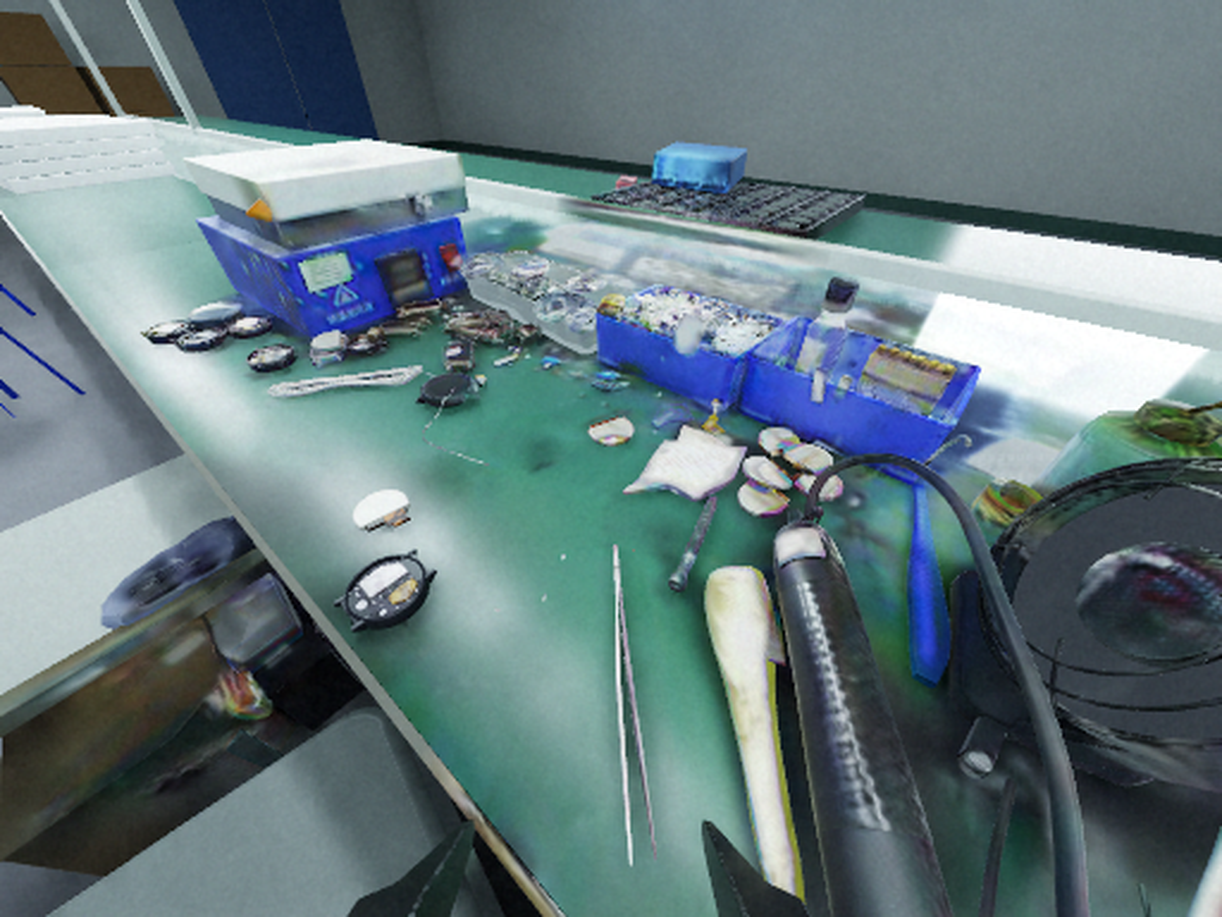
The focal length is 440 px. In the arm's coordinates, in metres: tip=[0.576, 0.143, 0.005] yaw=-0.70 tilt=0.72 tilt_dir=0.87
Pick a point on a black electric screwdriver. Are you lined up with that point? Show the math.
Black electric screwdriver: at (862, 751)
Spot straight below the gripper: (594, 857)
Offset right in the image ~ 0.095 m
Offset up in the image ~ 0.024 m
Image right, in the arm's axes = (cos(yaw), sin(yaw)) = (cos(-0.70), sin(-0.70)) = (0.765, -0.644)
Image up, in the arm's axes = (-sin(yaw), cos(yaw)) = (0.644, 0.765)
Move = offset right * image right + offset up * image up = 0.095 * (0.765, -0.644) + 0.024 * (0.644, 0.765) = (0.088, -0.043) m
Goal = tip + move = (0.576, 0.143) + (0.088, -0.043) = (0.664, 0.100) m
Length of the move = sqrt(0.088**2 + (-0.043)**2) = 0.098 m
Lined up (within 0.02 m)? 0.098 >= 0.02, so no
